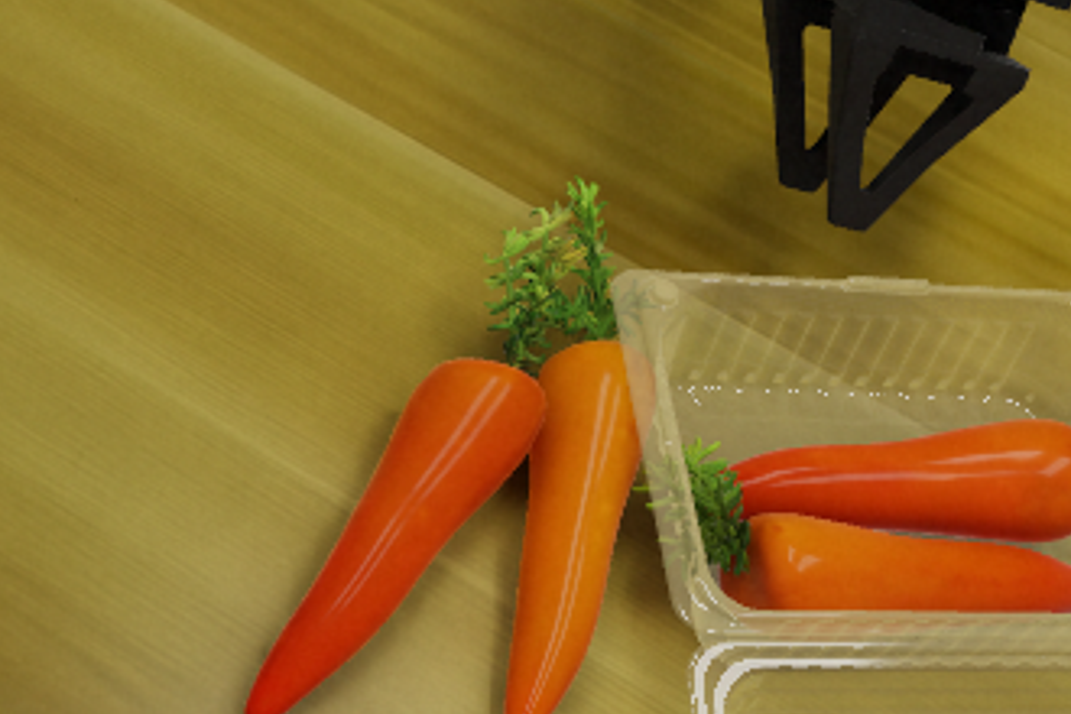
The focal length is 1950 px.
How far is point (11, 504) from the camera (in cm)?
63.7
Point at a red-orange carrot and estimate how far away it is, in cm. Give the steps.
Position in the image: (462, 446)
Endpoints: (386, 450), (483, 502)
Apparent span = sqrt((483 - 386)^2 + (502 - 450)^2) = 110 px
True span ≈ 3.6 cm
Distance from the camera = focal length * true span / apparent span = 1950 * 3.6 / 110 = 63.8 cm
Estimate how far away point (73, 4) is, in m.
0.79
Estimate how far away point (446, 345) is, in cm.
71.6
